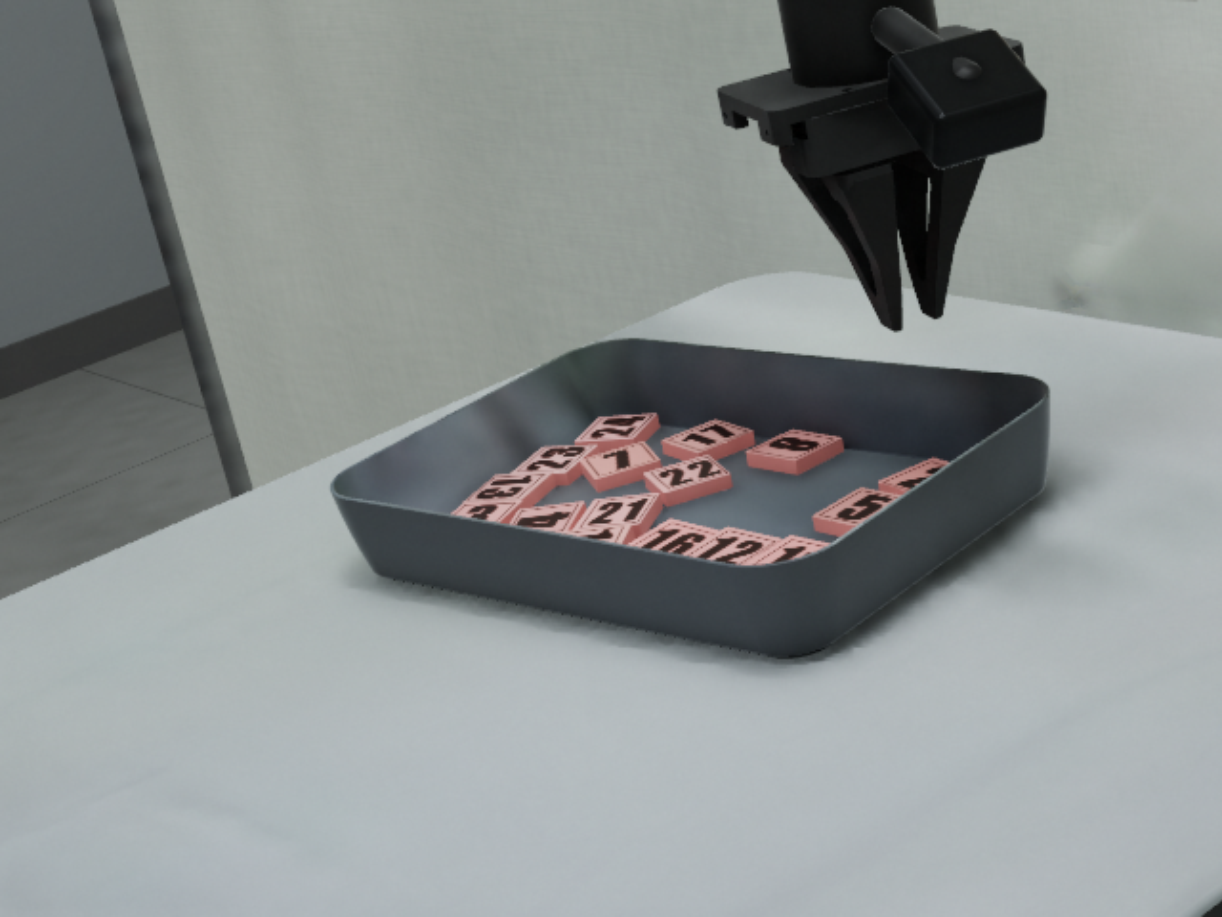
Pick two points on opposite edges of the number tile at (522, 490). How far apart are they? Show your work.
Real size ≈ 3.3 cm
Endpoints: (477, 490), (551, 490)
Size in the image = 551 - 477 = 74 px
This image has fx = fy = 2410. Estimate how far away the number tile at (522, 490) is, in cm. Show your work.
Distance = focal length * real size / size in the image = 2410 * 3.3 / 74 = 107.5 cm
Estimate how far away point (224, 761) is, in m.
0.87
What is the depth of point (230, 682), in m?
0.94
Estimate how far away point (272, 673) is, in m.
0.94
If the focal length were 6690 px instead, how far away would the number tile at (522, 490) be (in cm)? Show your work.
Distance = focal length * real size / size in the image = 6690 * 3.3 / 74 = 298.3 cm
